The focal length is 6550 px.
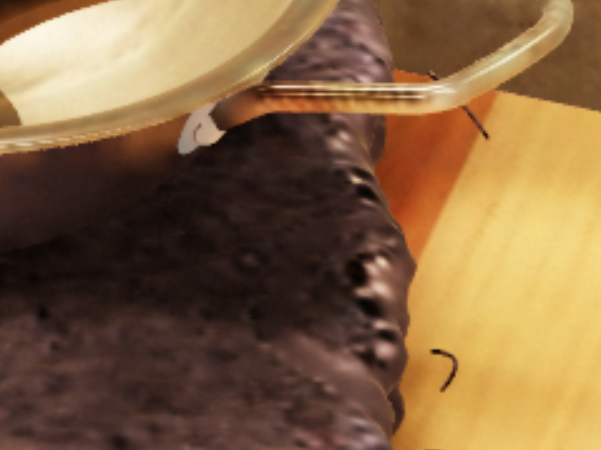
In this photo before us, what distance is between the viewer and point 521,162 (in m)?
0.69

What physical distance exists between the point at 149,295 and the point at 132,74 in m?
0.03

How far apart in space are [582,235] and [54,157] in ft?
0.28

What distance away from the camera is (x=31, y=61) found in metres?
0.66

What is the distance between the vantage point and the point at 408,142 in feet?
2.25

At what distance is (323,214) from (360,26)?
38mm

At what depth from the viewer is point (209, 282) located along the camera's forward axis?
633 millimetres

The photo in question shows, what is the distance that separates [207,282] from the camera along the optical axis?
0.63 m

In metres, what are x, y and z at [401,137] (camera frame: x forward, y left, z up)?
(0.688, -0.011, 0.009)

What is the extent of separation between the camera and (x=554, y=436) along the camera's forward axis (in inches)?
25.32

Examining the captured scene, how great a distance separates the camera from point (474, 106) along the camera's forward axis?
27.34 inches

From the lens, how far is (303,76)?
2.191ft

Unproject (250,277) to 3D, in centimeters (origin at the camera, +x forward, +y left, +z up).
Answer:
(63.5, 0.5, -0.5)

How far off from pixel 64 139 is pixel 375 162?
0.272 ft

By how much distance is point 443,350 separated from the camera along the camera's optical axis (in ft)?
2.10

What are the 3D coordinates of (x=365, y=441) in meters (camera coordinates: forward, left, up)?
(0.614, -0.006, -0.020)
